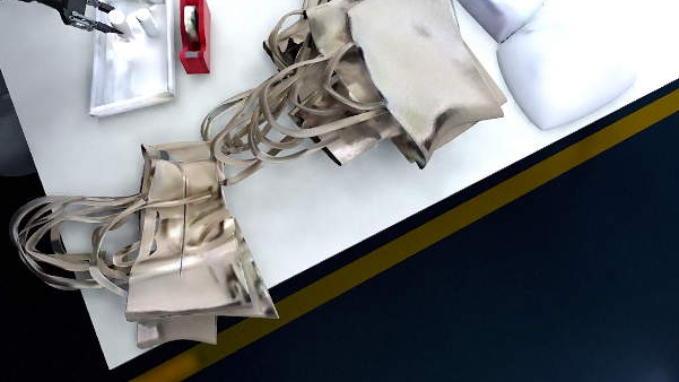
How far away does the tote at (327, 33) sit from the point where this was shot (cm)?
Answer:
101.9 cm
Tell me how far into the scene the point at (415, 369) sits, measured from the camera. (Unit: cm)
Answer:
170.5 cm
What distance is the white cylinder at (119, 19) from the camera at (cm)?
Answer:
97.8 cm
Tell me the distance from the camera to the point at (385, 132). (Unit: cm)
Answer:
101.0 cm
